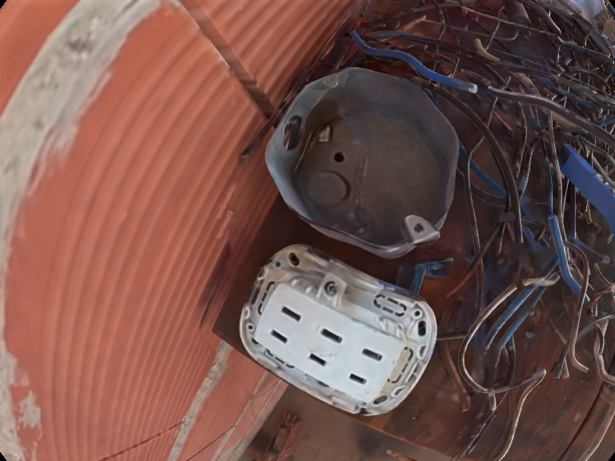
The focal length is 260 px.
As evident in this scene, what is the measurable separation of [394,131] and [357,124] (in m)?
0.023

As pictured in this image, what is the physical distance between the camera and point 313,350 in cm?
10.2

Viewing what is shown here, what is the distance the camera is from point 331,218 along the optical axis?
0.140 meters

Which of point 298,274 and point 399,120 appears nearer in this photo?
point 298,274

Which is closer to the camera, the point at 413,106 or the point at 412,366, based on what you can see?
the point at 412,366

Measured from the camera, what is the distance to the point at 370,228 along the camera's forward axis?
5.28 inches

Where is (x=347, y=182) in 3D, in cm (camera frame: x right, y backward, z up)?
(2.3, -14.5, 2.7)

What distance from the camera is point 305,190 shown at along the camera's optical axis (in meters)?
0.149

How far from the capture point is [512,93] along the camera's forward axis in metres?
0.071

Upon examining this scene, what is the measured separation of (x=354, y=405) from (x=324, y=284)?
0.068 m

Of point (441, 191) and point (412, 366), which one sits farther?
point (441, 191)

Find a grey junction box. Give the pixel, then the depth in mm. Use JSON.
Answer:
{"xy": [372, 135], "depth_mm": 148}

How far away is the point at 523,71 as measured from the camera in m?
0.100

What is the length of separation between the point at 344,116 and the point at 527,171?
0.121m

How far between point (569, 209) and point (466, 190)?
8.5cm

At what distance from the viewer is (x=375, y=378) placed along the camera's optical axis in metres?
0.097

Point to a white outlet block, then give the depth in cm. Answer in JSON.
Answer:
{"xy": [324, 351], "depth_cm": 10.1}

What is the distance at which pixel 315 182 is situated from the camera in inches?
5.90

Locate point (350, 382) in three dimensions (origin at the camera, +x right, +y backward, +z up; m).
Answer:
(0.018, -0.098, -0.065)
